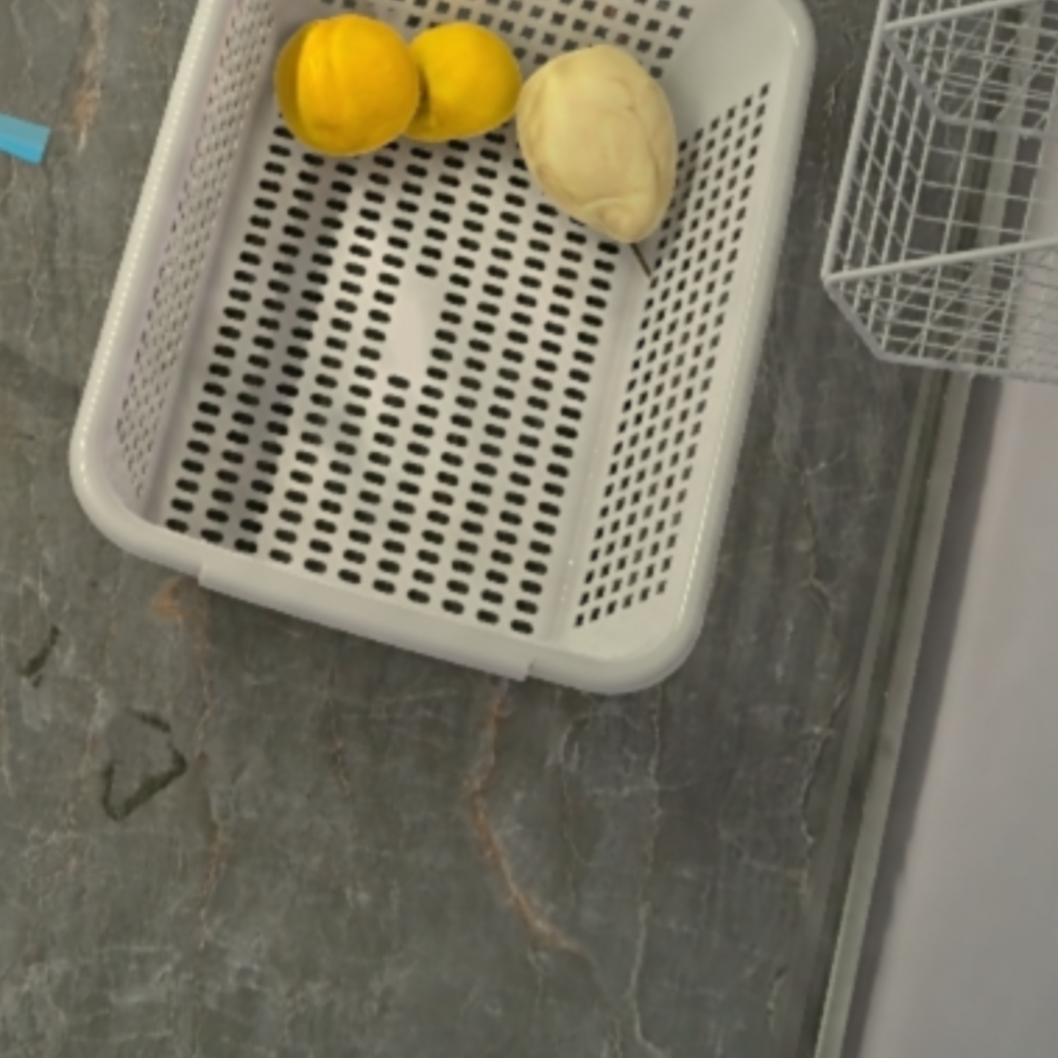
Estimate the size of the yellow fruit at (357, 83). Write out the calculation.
Actual size: about 6.4 cm
Opposite edges: (276, 99), (415, 72)
Apparent size = sqrt((415 - 276)^2 + (99 - 72)^2) = 142 px
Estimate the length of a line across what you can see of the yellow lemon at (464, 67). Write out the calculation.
Actual size: about 5.3 cm
Opposite edges: (460, 139), (467, 22)
Apparent size = sqrt((467 - 460)^2 + (139 - 22)^2) = 117 px
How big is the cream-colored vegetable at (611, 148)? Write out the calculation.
Actual size: about 8.5 cm
Opposite edges: (535, 72), (669, 206)
Apparent size = sqrt((669 - 535)^2 + (206 - 72)^2) = 190 px
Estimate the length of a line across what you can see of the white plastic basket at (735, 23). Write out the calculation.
Actual size: about 26.9 cm
Opposite edges: (148, 175), (761, 350)
Apparent size = sqrt((761 - 148)^2 + (350 - 175)^2) = 637 px
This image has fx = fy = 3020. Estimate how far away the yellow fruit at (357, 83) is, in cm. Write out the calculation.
Distance = focal length * actual size / apparent size = 3020 * 6.4 / 142 = 136.1 cm
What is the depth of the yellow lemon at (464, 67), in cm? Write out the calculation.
Distance = focal length * actual size / apparent size = 3020 * 5.3 / 117 = 136.8 cm
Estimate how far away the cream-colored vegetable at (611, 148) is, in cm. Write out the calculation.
Distance = focal length * actual size / apparent size = 3020 * 8.5 / 190 = 135.1 cm
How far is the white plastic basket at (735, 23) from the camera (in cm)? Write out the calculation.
Distance = focal length * actual size / apparent size = 3020 * 26.9 / 637 = 127.5 cm
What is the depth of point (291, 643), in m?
1.321
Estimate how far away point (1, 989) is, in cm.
125.3
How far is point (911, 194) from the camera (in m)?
1.436
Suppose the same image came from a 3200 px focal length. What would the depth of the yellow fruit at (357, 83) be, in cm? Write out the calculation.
Distance = focal length * actual size / apparent size = 3200 * 6.4 / 142 = 144.2 cm
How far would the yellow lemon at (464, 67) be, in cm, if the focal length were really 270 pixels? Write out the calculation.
Distance = focal length * actual size / apparent size = 270 * 5.3 / 117 = 12.2 cm
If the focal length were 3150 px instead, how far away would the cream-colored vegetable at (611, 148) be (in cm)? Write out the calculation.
Distance = focal length * actual size / apparent size = 3150 * 8.5 / 190 = 140.9 cm
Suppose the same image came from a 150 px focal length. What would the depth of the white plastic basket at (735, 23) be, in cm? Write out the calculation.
Distance = focal length * actual size / apparent size = 150 * 26.9 / 637 = 6.3 cm
